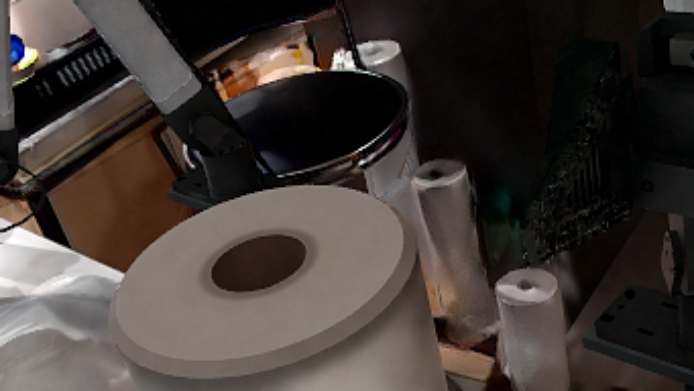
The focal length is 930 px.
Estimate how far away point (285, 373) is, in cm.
29.8
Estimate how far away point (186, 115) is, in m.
1.049
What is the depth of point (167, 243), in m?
0.367
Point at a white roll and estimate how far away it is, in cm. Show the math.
Location: (446, 249)
Edges: (437, 159), (468, 317)
Span in pixels = √((468 − 437)² + (317 − 159)²) = 161 px
Actual span ≈ 36.6 cm
Depth = focal length × actual span ÷ span in pixels = 930 × 36.6 ÷ 161 = 211.4 cm
